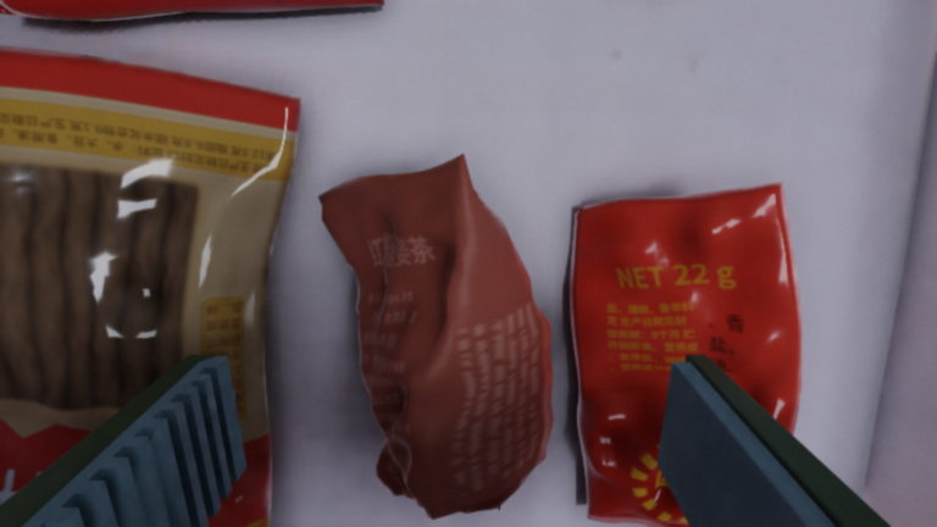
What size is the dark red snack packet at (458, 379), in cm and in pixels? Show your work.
Actual size ≈ 7.4 cm
Endpoints: (415, 172), (486, 509)
Size in the image = √((486 − 415)² + (509 − 172)²) = 344 px
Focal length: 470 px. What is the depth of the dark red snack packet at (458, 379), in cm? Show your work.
Depth = focal length × actual size ÷ size in the image = 470 × 7.4 ÷ 344 = 10.1 cm
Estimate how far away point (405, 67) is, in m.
0.120
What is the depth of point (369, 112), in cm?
12.0
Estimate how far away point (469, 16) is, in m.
0.121
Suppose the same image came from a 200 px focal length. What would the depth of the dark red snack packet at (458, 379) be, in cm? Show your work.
Depth = focal length × actual size ÷ size in the image = 200 × 7.4 ÷ 344 = 4.3 cm
